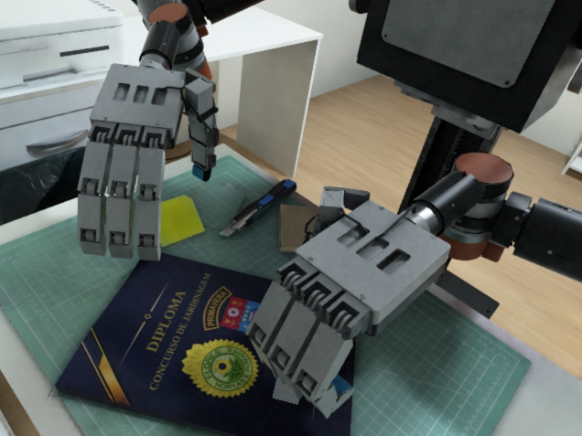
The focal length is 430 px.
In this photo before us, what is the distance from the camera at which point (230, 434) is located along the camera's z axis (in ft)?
1.448

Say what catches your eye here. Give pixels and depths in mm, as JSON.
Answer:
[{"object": "white printer", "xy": [42, 31], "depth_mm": 1085}, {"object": "utility knife", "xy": [261, 206], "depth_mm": 721}]

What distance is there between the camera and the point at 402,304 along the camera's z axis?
0.391 meters

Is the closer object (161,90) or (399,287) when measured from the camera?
(399,287)

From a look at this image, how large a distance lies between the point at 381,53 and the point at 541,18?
0.806ft

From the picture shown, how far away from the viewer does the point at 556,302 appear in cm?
185.4

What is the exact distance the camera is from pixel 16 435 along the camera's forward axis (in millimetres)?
1155

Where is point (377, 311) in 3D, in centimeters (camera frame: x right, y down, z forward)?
(7.1, 7.7, 35.7)

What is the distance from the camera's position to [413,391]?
51.8 centimetres

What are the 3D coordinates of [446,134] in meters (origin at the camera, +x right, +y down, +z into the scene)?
(0.367, -0.197, 1.026)

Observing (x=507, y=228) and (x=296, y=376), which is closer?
(x=296, y=376)

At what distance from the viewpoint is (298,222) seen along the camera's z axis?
0.707 m

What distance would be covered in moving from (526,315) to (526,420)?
1432mm

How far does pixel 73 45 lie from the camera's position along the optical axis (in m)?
1.157

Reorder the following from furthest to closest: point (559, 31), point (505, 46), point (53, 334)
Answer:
point (505, 46), point (559, 31), point (53, 334)

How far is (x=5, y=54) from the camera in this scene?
1.051 metres

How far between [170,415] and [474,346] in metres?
0.395

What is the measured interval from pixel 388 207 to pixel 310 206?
1501 mm
